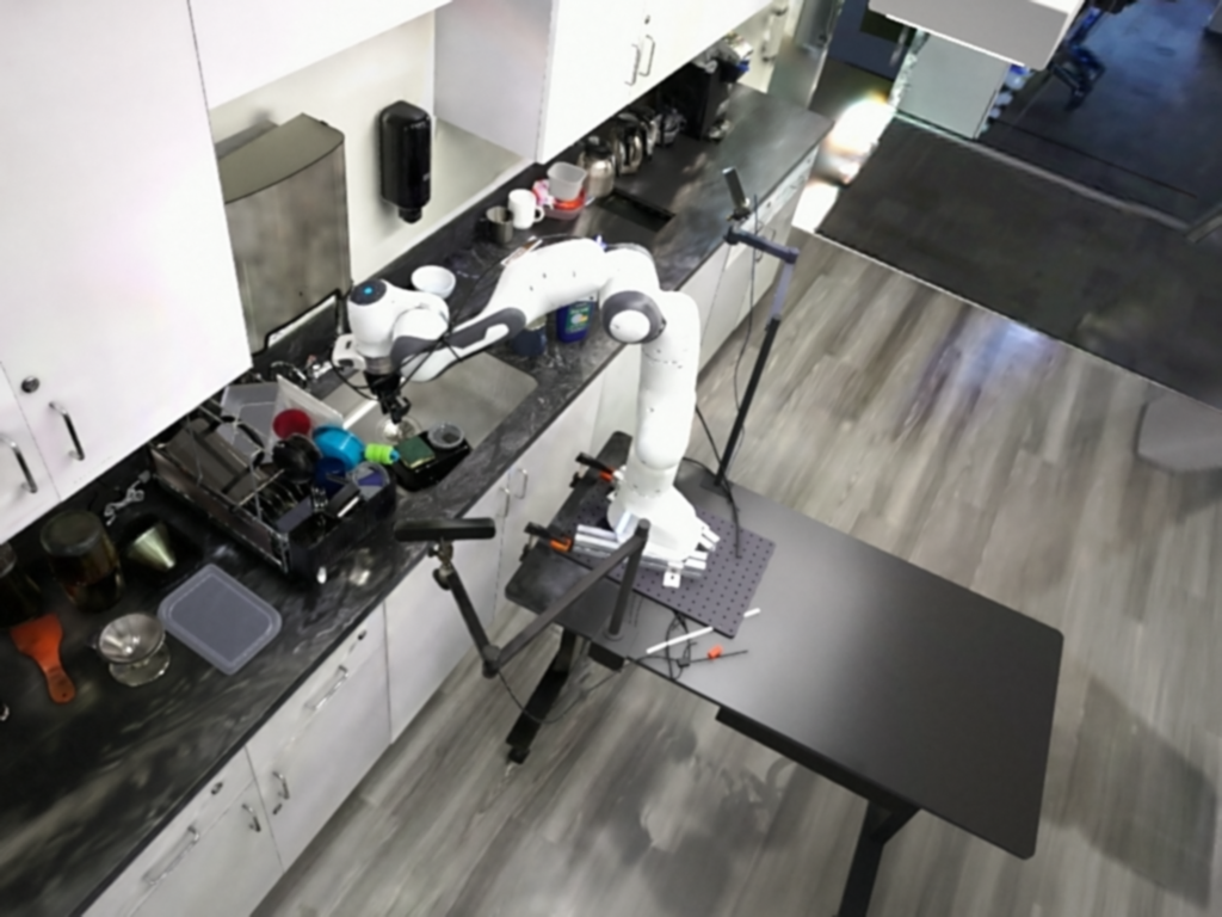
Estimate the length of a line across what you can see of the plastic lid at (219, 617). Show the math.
Actual size ≈ 15.5 cm
Edge pixels: (195, 650), (243, 585)
Size in pixels = √((243 - 195)² + (650 - 585)²) = 81 px
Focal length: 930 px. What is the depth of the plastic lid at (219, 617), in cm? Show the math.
Depth = focal length · actual size / size in pixels = 930 · 15.5 / 81 = 178.0 cm
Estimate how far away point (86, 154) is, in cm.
117.9
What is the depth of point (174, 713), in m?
1.69
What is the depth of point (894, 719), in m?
1.98
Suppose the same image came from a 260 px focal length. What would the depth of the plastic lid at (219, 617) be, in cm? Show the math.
Depth = focal length · actual size / size in pixels = 260 · 15.5 / 81 = 49.8 cm
